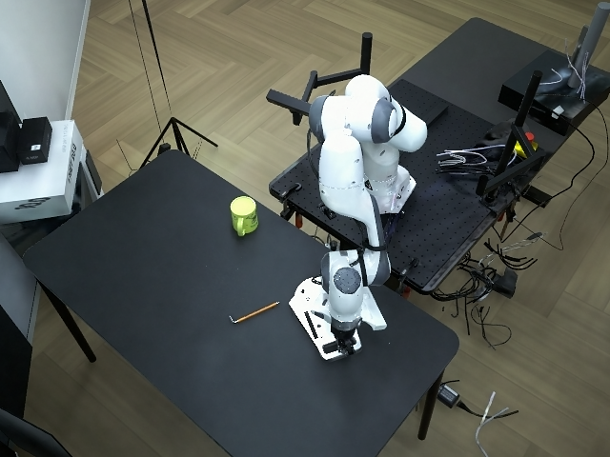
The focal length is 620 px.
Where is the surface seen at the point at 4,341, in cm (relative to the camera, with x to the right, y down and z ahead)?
(-117.1, 44.0, 240.6)

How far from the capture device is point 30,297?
2.739m

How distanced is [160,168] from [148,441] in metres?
1.071

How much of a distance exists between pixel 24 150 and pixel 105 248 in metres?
0.688

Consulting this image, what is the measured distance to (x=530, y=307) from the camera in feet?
9.106

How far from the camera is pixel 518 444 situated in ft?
7.851

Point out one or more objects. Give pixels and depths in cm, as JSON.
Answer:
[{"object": "green mug", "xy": [248, 225], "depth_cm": 206.5}, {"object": "black box", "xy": [30, 148], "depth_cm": 244.8}, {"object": "white carton", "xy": [27, 186], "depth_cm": 241.4}]

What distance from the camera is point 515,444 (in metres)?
2.393

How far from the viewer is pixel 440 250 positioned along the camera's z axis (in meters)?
2.001

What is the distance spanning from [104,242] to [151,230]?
0.518ft

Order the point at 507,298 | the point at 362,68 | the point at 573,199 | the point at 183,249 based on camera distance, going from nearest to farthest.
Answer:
the point at 183,249 < the point at 362,68 < the point at 507,298 < the point at 573,199

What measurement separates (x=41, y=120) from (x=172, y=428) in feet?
4.488

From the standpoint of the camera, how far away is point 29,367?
2619 millimetres

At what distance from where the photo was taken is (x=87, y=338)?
2713 millimetres

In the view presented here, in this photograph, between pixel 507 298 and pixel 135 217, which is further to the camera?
pixel 507 298

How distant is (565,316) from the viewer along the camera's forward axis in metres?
2.742

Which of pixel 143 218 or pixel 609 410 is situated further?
pixel 609 410

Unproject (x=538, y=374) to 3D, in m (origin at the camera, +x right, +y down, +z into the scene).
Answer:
(0.970, 0.609, 2.572)
